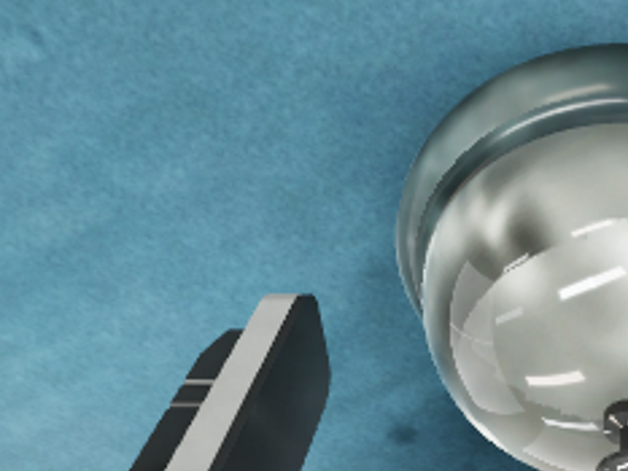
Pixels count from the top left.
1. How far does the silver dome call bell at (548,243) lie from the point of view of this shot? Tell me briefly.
Depth: 102 millimeters.
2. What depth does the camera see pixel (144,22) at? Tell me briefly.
Its depth is about 138 millimeters.
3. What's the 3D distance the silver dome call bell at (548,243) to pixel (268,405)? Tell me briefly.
Approximately 43 millimeters.
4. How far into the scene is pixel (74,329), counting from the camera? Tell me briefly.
185 millimeters from the camera.
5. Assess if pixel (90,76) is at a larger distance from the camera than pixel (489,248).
Yes.
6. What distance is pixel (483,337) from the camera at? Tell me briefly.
About 111 millimeters from the camera.
